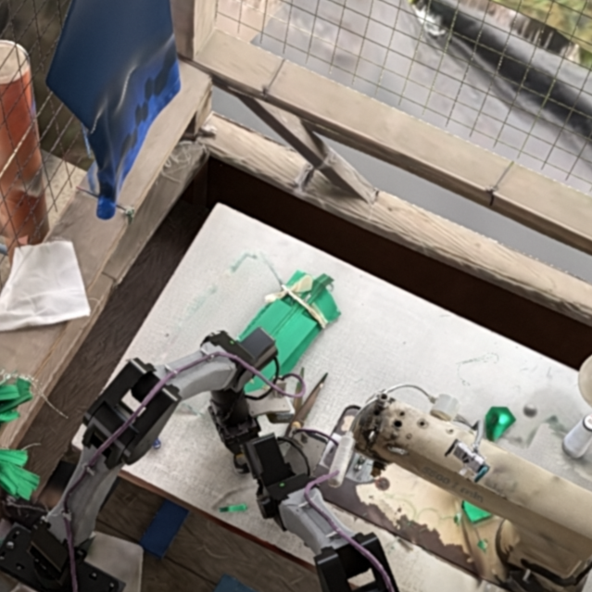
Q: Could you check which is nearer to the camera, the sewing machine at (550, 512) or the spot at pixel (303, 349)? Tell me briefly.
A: The sewing machine at (550, 512) is nearer the lens.
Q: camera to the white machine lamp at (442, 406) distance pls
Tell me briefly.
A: Estimated at 2.13 meters.
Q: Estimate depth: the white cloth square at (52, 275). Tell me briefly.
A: Estimated at 2.34 meters.
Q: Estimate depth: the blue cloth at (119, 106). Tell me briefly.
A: 2.24 meters from the camera.
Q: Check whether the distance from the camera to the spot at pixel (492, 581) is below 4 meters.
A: Yes
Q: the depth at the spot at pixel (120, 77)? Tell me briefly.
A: 2.19 meters or so.
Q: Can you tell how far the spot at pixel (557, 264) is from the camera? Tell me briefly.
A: Close to 3.33 meters.
